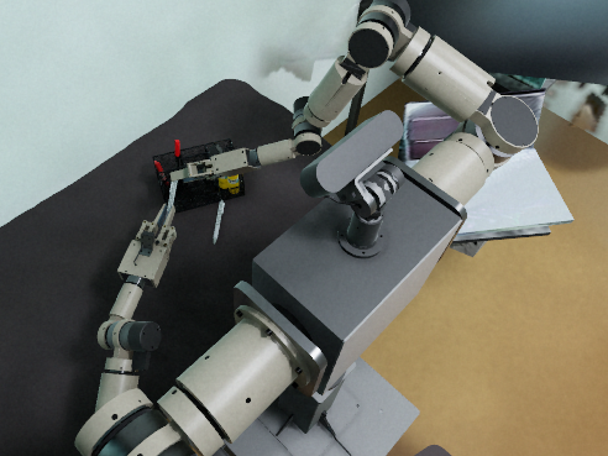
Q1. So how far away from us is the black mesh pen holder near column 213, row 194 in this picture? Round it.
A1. 1.4 m

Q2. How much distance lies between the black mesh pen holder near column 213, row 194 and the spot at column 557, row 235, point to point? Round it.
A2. 1.7 m

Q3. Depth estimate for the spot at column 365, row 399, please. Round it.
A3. 1.6 m

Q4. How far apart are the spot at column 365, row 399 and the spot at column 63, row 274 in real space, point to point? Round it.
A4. 1.0 m

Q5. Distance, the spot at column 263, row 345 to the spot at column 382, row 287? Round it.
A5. 0.2 m

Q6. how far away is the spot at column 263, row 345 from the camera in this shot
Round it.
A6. 0.7 m

